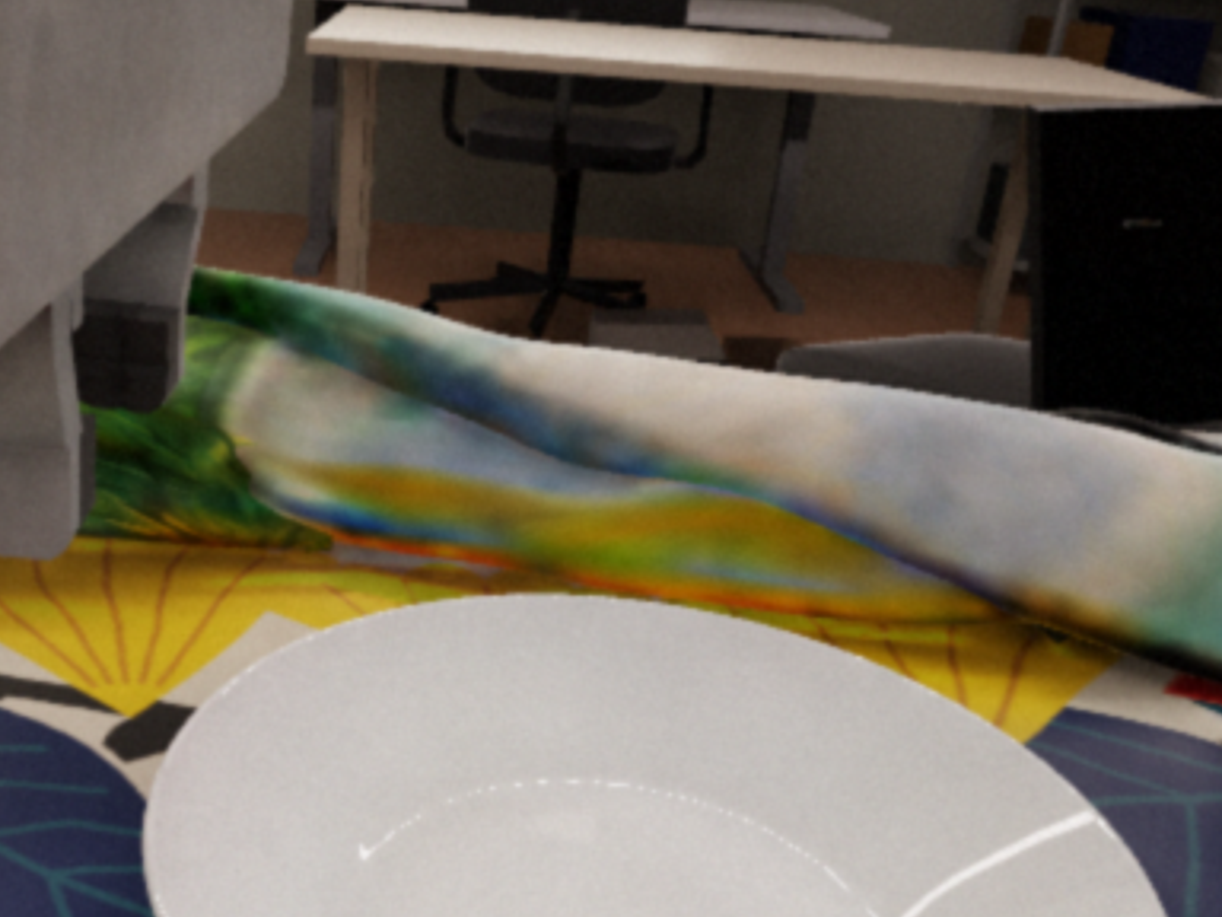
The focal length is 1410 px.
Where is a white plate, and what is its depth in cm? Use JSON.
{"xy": [482, 842], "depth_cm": 33.0}
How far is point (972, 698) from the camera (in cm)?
41.0
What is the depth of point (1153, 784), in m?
0.372
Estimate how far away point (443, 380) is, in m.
0.488
